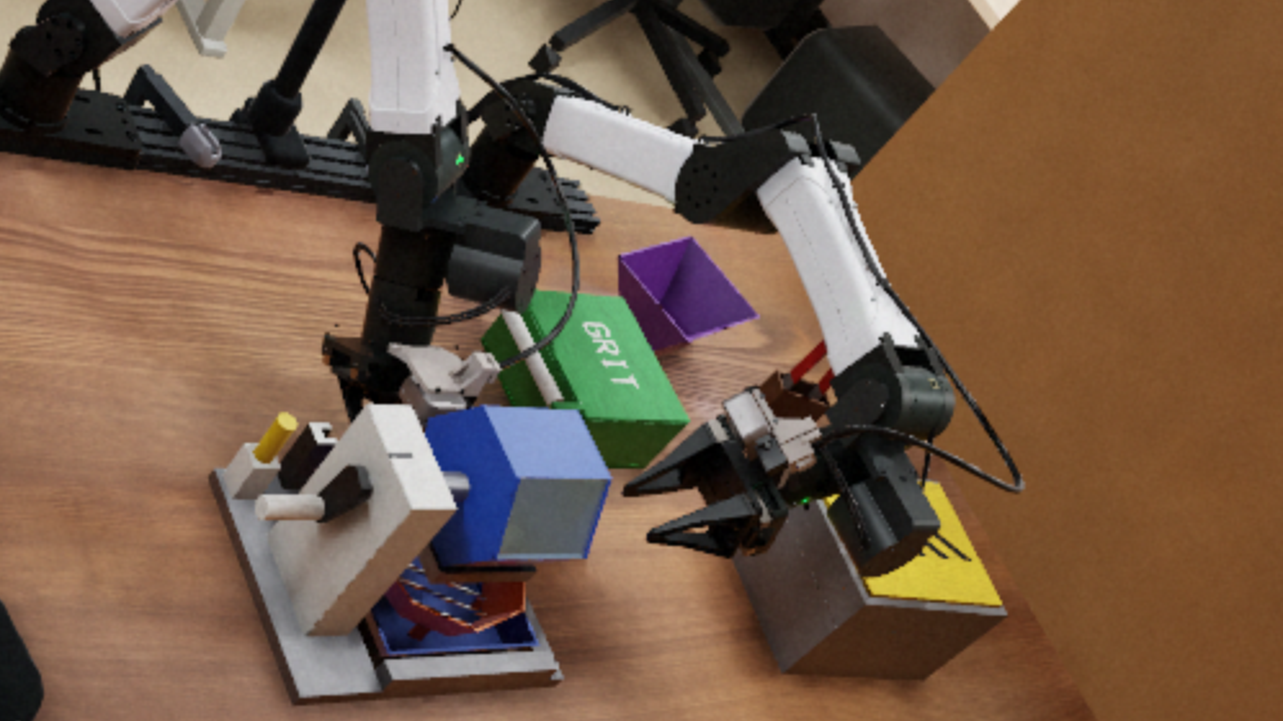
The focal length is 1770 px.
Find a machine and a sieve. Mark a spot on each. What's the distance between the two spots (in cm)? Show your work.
Machine: pixel (300, 524), depth ~ 130.9 cm
Sieve: pixel (501, 608), depth ~ 139.8 cm
Gap across the image ~ 16.6 cm
Depth gap = 139.8 - 130.9 = 8.9 cm
Total distance = sqrt(gap across the image**2 + depth gap**2) = sqrt(16.6**2 + 8.9**2) = 18.8 cm
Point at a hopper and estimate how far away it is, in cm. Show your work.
Pixel: (691, 305)
Opposite edges: (663, 242), (701, 337)
Span in pixels = sqrt((701 - 663)**2 + (337 - 242)**2) = 102 px
Physical span ~ 10.4 cm
Depth = focal length * physical span / span in pixels = 1770 * 10.4 / 102 = 180.5 cm
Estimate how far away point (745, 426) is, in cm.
132.8
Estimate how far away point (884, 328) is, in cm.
137.5
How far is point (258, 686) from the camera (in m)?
1.276
